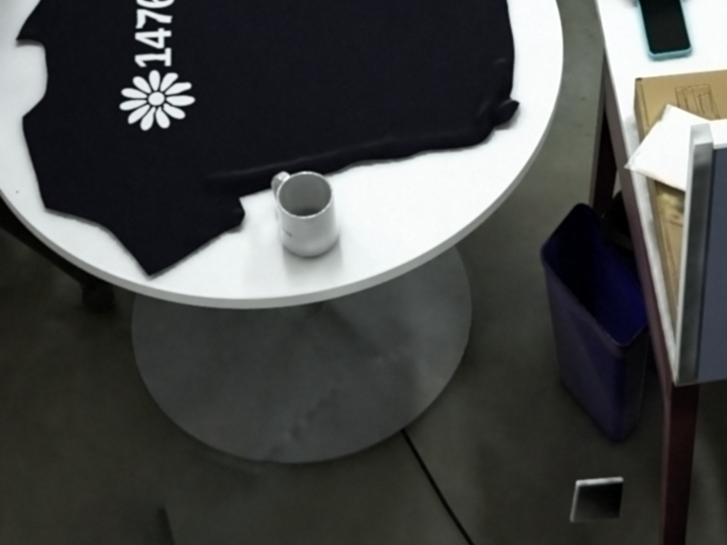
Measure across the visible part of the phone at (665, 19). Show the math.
Physical size: about 7.0 cm
Edges: (641, 25), (684, 16)
Apparent size = sqrt((684 - 641)^2 + (25 - 16)^2) = 44 px
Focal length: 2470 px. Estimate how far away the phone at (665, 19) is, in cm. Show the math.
Distance = focal length * physical size / apparent size = 2470 * 7.0 / 44 = 393.0 cm
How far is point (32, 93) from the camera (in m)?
3.76
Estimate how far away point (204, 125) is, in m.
3.71
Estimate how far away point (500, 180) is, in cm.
365.6
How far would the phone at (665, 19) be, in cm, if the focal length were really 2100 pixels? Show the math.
Distance = focal length * physical size / apparent size = 2100 * 7.0 / 44 = 334.1 cm
